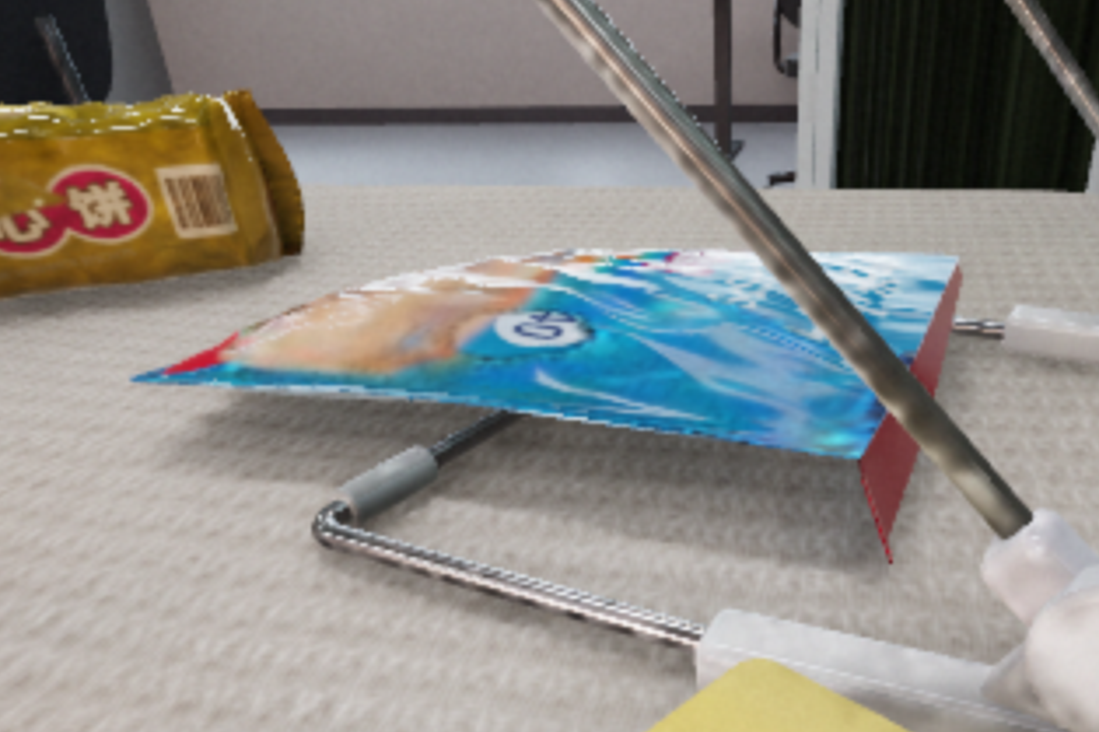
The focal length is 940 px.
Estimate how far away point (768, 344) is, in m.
0.206
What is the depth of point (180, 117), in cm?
32.0
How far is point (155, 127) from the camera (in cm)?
31.9
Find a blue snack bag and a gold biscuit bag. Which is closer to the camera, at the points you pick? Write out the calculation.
Blue snack bag: at (677, 341), depth: about 20.5 cm
Gold biscuit bag: at (89, 169), depth: about 31.9 cm
Depths: 20.5 < 31.9
Closer to the camera: blue snack bag
